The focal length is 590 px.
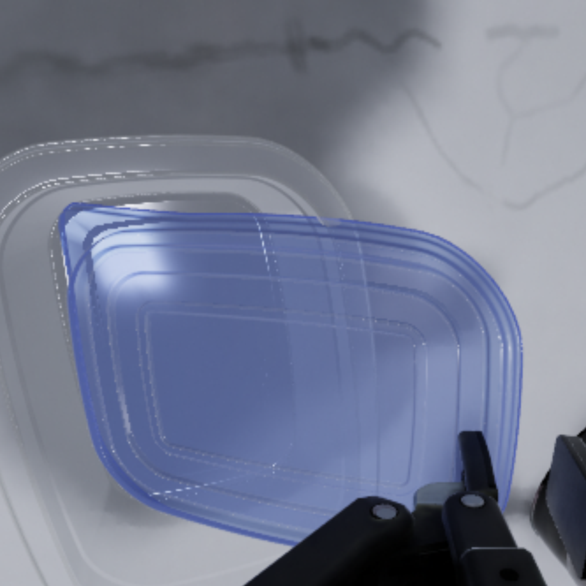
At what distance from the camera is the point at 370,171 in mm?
257

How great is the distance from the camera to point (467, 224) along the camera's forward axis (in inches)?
10.62

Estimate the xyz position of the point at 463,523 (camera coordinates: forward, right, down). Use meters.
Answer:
(0.103, 0.033, 0.044)

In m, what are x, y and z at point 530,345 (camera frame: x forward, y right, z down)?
(0.289, 0.125, 0.028)

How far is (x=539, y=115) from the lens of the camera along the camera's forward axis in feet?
0.879

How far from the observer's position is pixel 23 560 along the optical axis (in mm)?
255

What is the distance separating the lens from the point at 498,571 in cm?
8.3

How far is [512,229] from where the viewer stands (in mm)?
275

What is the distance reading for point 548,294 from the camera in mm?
286

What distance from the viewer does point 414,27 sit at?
9.88 inches

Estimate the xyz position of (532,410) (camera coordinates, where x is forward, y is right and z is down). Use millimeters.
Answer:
(297, 132, 64)

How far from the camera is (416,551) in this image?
0.106 metres
